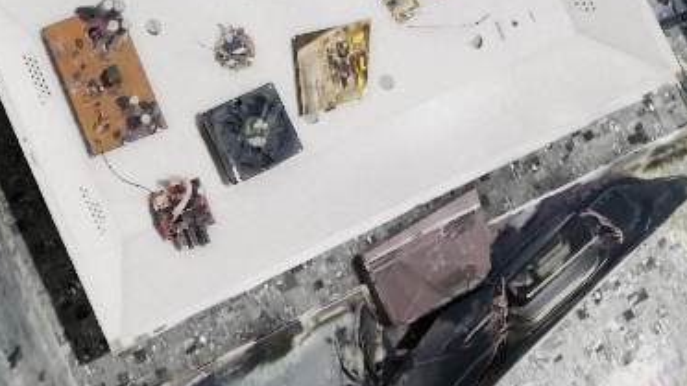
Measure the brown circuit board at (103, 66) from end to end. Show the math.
Real size ≈ 14.3 cm
Endpoints: (82, 13), (133, 141)
Size in pixels = √((133 - 82)² + (141 - 13)²) = 138 px
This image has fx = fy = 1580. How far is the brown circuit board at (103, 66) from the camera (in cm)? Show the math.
Distance = focal length · real size / size in pixels = 1580 · 14.3 / 138 = 163.7 cm
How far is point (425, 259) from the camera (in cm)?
165.8
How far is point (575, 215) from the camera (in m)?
1.683
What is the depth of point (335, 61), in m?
1.696
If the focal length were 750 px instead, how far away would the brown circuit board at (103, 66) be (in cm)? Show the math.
Distance = focal length · real size / size in pixels = 750 · 14.3 / 138 = 77.7 cm
